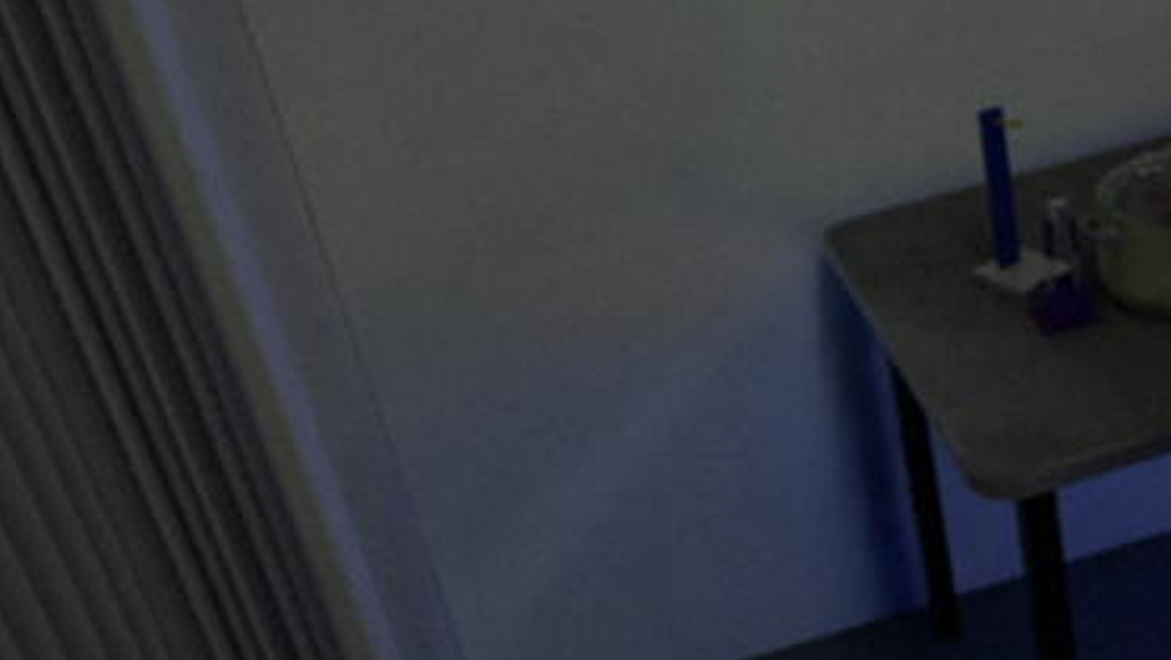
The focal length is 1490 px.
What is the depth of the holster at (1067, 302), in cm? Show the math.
True size ≈ 8.3 cm
Endpoints: (1029, 312), (1091, 297)
Apparent size = √((1091 - 1029)² + (312 - 297)²) = 64 px
Depth = focal length × true size / apparent size = 1490 × 8.3 / 64 = 193.2 cm
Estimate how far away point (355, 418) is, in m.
2.021
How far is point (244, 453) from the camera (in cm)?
128.7
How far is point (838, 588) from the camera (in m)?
2.545
